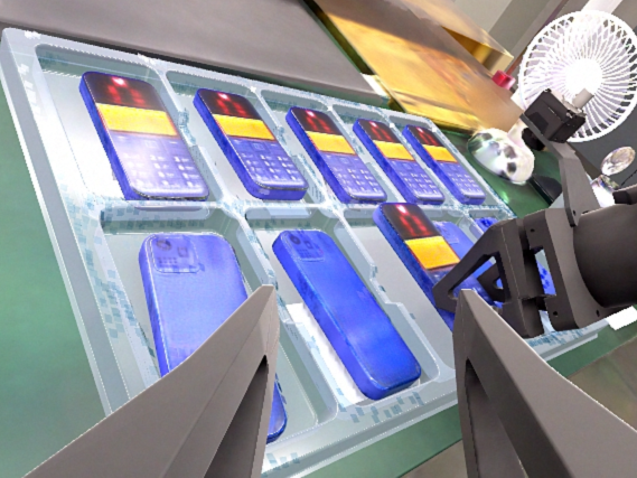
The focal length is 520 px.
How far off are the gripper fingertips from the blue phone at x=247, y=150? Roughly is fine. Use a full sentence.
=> The distance from the fingertips to the blue phone at x=247, y=150 is 31 cm.
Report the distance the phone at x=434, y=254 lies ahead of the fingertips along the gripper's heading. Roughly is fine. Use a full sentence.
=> Measured along the approach axis, the fingertips are short of the phone at x=434, y=254 by 22 cm.
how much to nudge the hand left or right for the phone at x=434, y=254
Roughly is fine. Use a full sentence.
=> The sideways correction needed to align the end effector with the phone at x=434, y=254 is 5 cm right.
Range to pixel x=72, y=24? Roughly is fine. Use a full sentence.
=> In this image, the depth of pixel x=72, y=24 is roughly 40 cm.
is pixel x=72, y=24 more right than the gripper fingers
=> No
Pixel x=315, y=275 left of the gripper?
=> Yes
